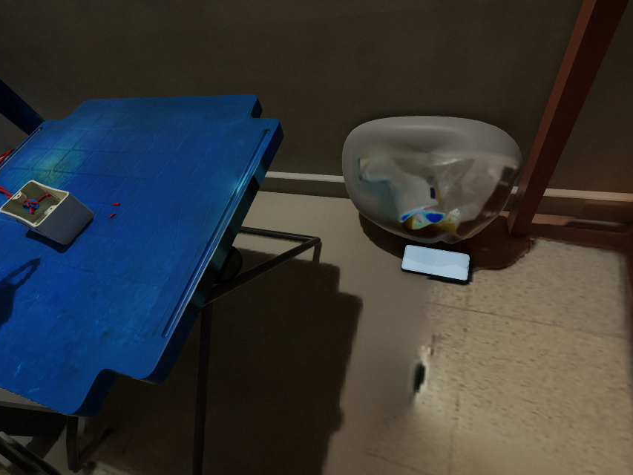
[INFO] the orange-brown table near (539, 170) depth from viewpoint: 66.2 centimeters
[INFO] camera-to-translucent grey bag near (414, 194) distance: 69.7 centimeters
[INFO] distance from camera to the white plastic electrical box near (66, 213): 42.7 centimeters
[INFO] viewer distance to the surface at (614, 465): 57.1 centimeters
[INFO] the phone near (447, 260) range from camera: 82.6 centimeters
